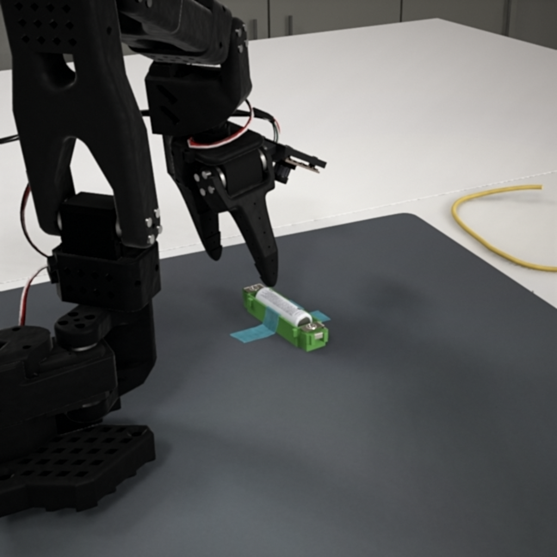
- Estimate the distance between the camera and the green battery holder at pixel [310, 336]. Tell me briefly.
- Approximately 634 millimetres.
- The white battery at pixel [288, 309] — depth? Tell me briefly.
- 656 millimetres, roughly.
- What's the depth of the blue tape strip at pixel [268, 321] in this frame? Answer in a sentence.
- I'd estimate 667 millimetres.
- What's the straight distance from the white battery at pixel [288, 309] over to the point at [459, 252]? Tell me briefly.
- Roughly 192 millimetres.
